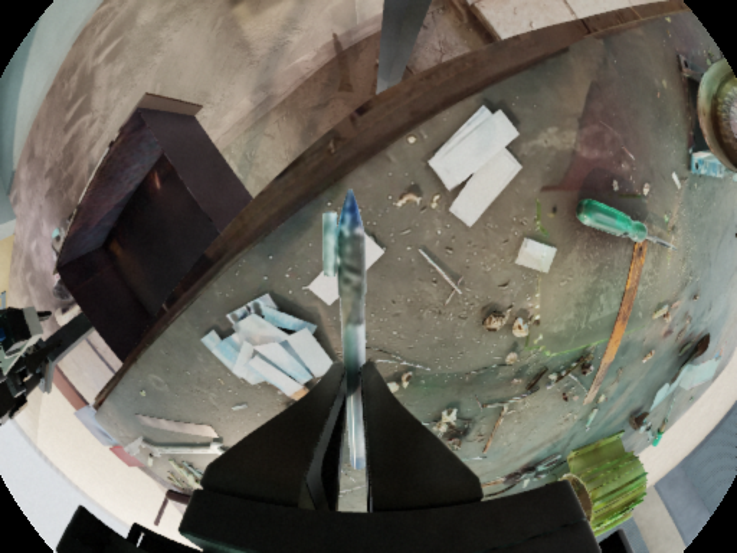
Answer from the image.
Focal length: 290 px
(1) What's the depth of the spot at pixel <501, 346> in this frame?
A) 0.447 m
B) 0.222 m
Solution: B) 0.222 m
(2) Is the pale blue pen near <340, 251> nearer than 0.057 m to the camera or not?
A) No
B) Yes
Solution: A) No
(3) What's the depth of the loose paper strip near <472, 149> in this frame?
A) 0.161 m
B) 0.035 m
C) 0.097 m
D) 0.059 m
Solution: A) 0.161 m
(4) what is distance of the spot at pixel <89, 265> to the camera
A) 0.366 m
B) 1.192 m
C) 0.660 m
Solution: A) 0.366 m
(5) depth from camera for the green screwdriver near <598, 221>
A) 0.160 m
B) 0.106 m
Solution: A) 0.160 m
(6) Of the spot at pixel <239, 401> and the spot at pixel <305, 277>, which one is farther from the camera?
A) the spot at pixel <305, 277>
B) the spot at pixel <239, 401>
Solution: B) the spot at pixel <239, 401>
(7) Of the spot at pixel <599, 450> and the spot at pixel <383, 182>, which has the smaller depth?
A) the spot at pixel <599, 450>
B) the spot at pixel <383, 182>
Solution: B) the spot at pixel <383, 182>
(8) What depth would a depth sensor at the camera report for the spot at pixel <665, 281>?
A) 0.198 m
B) 0.320 m
Solution: A) 0.198 m
